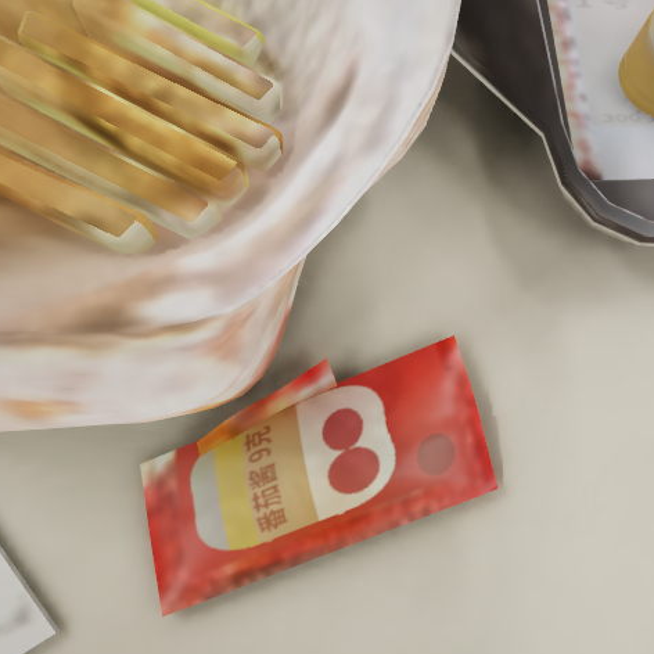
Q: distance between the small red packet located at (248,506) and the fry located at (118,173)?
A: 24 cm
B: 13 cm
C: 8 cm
C
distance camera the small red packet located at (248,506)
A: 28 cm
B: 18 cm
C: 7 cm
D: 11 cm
D
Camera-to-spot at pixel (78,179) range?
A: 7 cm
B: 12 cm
B
